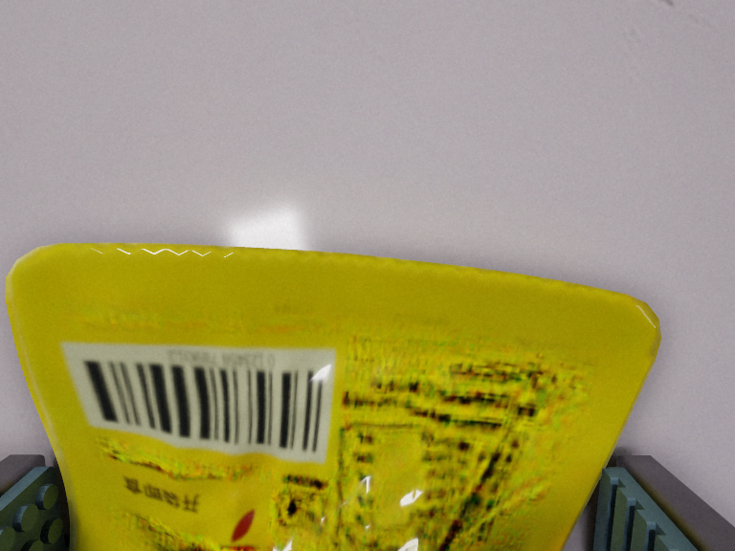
Please verify whether the lens is less than 0.2 m from the spot at pixel (330, 145). -> Yes.
what's the real distance the spot at pixel (330, 145) to the spot at pixel (365, 189) -> About 0.010 m.
So how far is the spot at pixel (687, 155) from the spot at pixel (136, 419)? -> About 0.095 m.
